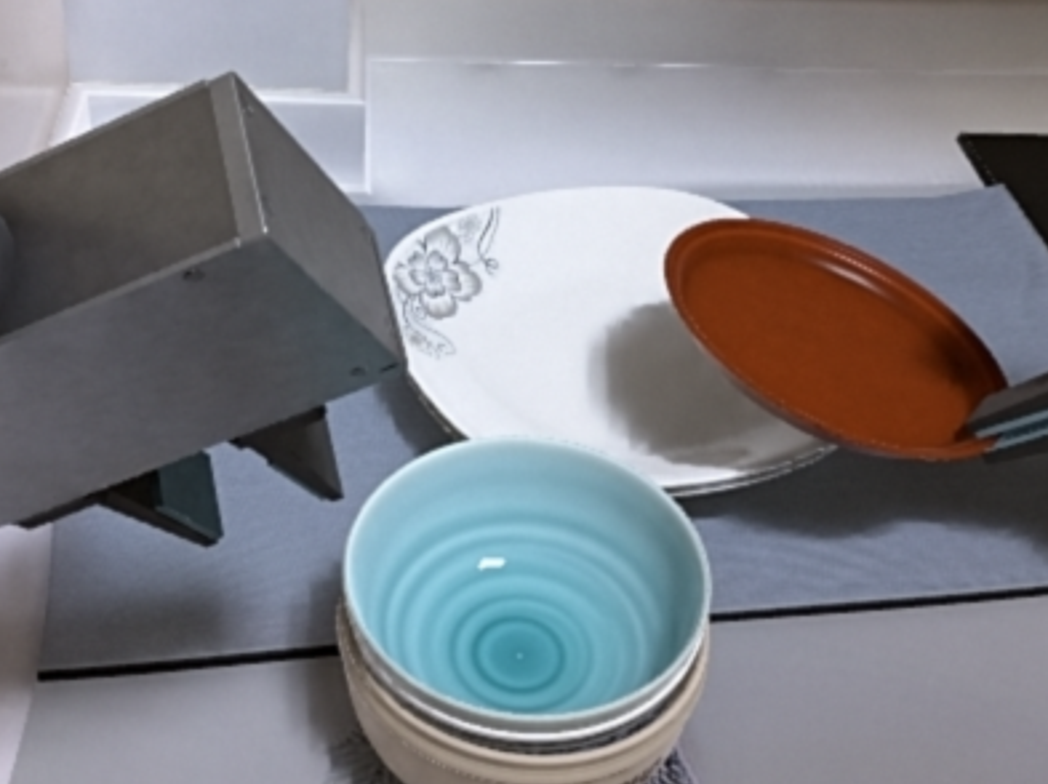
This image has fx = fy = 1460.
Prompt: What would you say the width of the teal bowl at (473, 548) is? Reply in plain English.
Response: Maybe 12.0cm.

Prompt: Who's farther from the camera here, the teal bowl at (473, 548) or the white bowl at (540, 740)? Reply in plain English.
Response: That's the teal bowl.

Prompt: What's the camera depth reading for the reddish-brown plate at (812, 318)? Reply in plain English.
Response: Roughly 61.3cm from the viewpoint.

